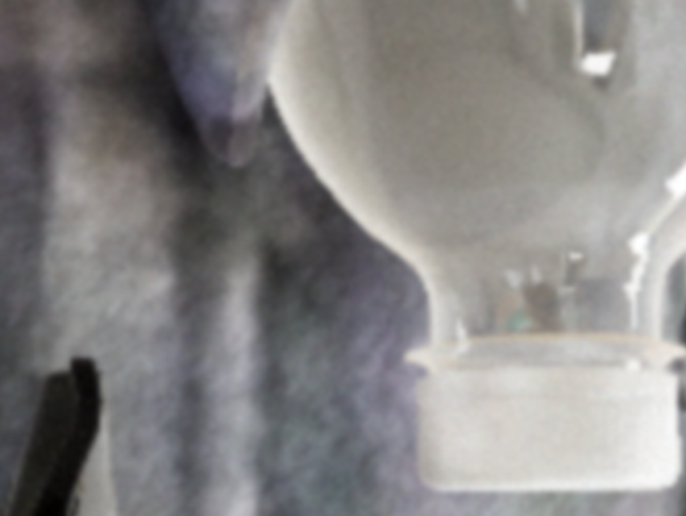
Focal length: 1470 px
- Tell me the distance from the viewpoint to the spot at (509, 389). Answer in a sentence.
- Measured from the camera, the spot at (509, 389) is 15.2 centimeters away.
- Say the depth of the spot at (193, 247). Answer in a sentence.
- From the look of it, the spot at (193, 247) is 16.8 centimeters from the camera.
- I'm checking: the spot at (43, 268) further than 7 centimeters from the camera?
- yes
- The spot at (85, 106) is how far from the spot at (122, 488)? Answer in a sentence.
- The vector from the spot at (122, 488) to the spot at (85, 106) has a length of 4.6 centimeters.
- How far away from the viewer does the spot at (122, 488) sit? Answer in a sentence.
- The camera sees the spot at (122, 488) at a depth of 17.3 centimeters.
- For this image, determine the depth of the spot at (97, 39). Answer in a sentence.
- The estimated depth of the spot at (97, 39) from the camera is 15.9 centimeters.
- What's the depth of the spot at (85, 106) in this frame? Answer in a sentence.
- The spot at (85, 106) has a depth from the camera of 16.0 centimeters.
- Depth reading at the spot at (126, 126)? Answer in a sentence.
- In this image, the depth of the spot at (126, 126) is roughly 16.2 centimeters.
